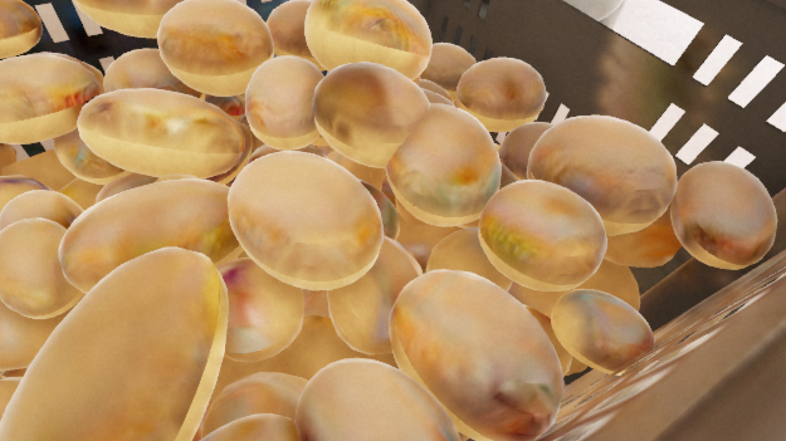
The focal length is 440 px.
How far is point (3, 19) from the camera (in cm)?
21.0
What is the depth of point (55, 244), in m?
0.160
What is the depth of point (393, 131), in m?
0.169
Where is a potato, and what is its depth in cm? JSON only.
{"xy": [5, 98], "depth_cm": 19.3}
